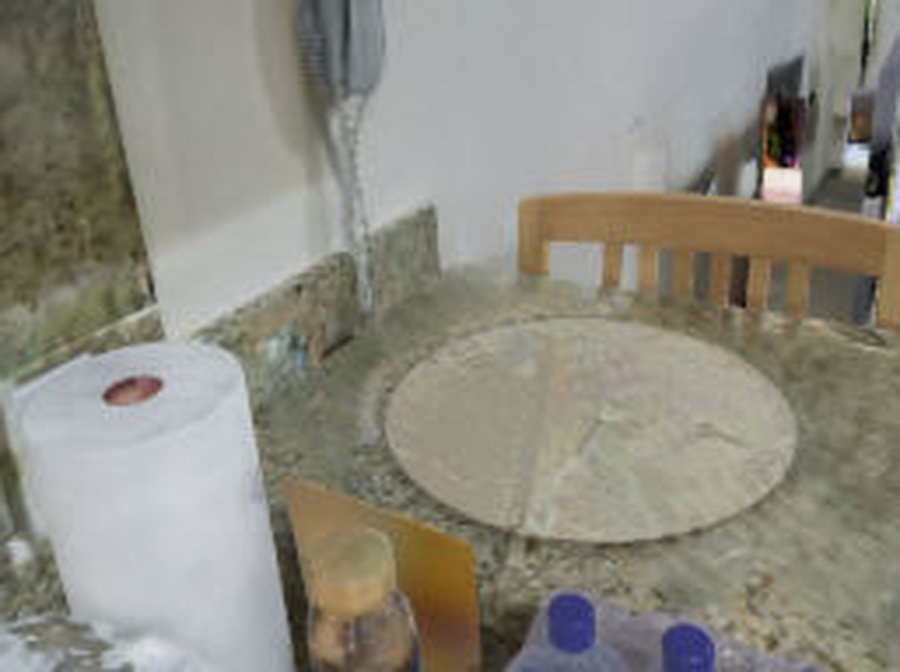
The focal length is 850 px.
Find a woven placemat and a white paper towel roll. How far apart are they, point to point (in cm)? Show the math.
Woven placemat: at (621, 407), depth ≈ 79.3 cm
White paper towel roll: at (96, 463), depth ≈ 51.2 cm
Gap in the image plane ≈ 38.8 cm
Depth gap = 79.3 - 51.2 = 28.1 cm
Total distance = √(gap in the image plane² + depth gap²) = √(38.8² + 28.1²) = 47.9 cm
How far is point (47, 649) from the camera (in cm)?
51.8
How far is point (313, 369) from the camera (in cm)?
93.1
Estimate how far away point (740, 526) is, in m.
0.639
